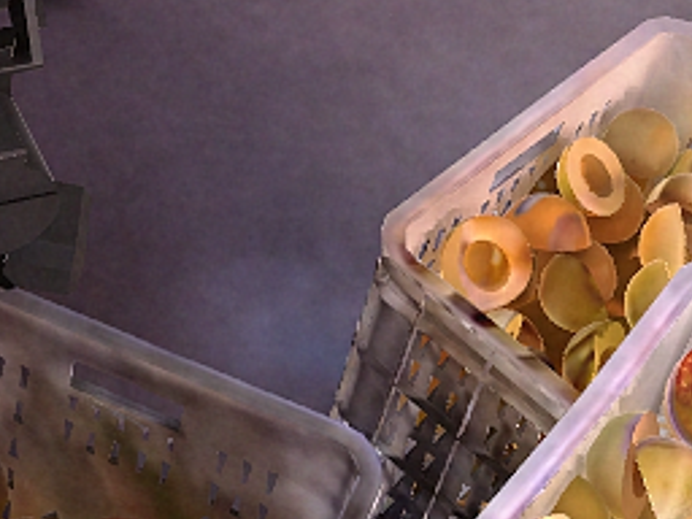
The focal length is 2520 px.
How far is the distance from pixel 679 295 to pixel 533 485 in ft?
0.520

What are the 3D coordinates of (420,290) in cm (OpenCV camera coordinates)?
(4.9, 2.1, 166.8)

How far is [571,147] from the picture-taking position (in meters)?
1.809

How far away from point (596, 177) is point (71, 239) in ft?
2.083

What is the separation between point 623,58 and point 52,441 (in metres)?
0.498

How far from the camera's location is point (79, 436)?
5.406ft

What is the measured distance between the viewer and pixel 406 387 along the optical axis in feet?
5.691

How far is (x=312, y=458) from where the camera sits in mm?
1573

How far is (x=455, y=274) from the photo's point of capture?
1.719 meters

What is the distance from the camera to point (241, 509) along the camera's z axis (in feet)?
5.371

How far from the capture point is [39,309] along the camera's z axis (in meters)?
1.584

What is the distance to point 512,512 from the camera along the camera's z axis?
1.210 metres

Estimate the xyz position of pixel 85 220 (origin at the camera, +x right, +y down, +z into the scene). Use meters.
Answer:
(-0.134, -0.020, 1.300)

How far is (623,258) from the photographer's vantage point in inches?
72.85

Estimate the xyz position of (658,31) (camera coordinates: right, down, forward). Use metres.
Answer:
(0.228, -0.167, 1.842)
